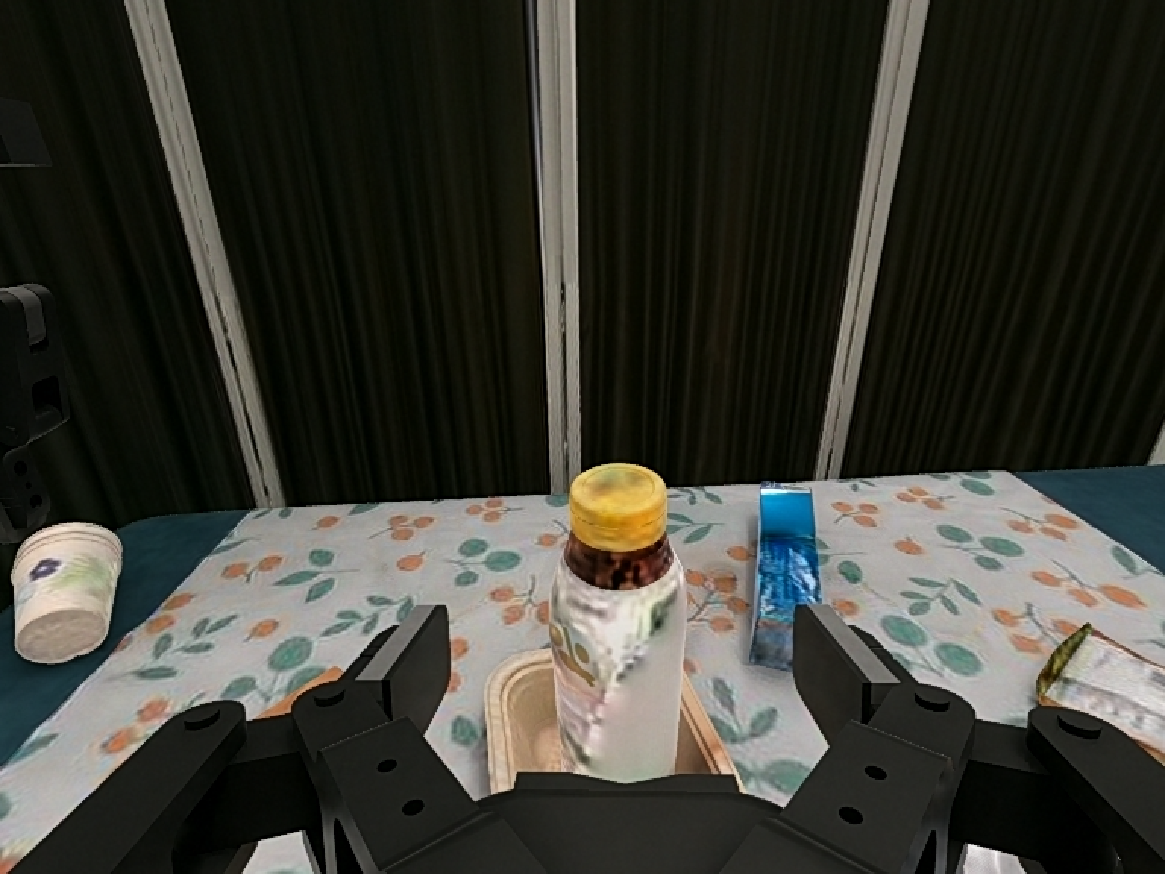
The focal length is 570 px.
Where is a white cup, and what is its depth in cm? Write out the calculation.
Location: (73, 624)
Edge pixels: (65, 537), (65, 661)
Apparent size = 661 − 537 = 124 px
Actual size ≈ 10.0 cm
Depth = focal length × actual size ÷ apparent size = 570 × 10.0 ÷ 124 = 46.0 cm
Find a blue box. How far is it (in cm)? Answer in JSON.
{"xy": [791, 543], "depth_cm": 47.4}
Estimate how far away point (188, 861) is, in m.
0.088
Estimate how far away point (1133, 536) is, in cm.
55.3
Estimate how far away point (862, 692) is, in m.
0.100
